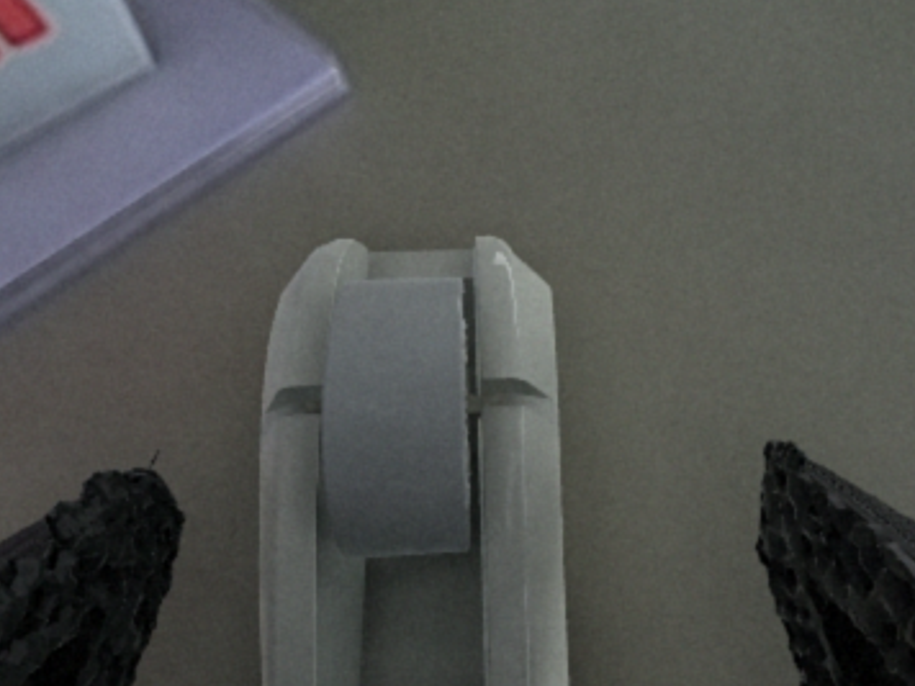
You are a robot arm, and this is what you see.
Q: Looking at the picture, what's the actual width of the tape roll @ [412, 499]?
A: Approx. 1.8 centimetres.
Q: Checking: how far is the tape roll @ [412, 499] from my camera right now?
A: Approx. 8.0 centimetres.
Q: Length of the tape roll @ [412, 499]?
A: Approx. 3.9 centimetres.
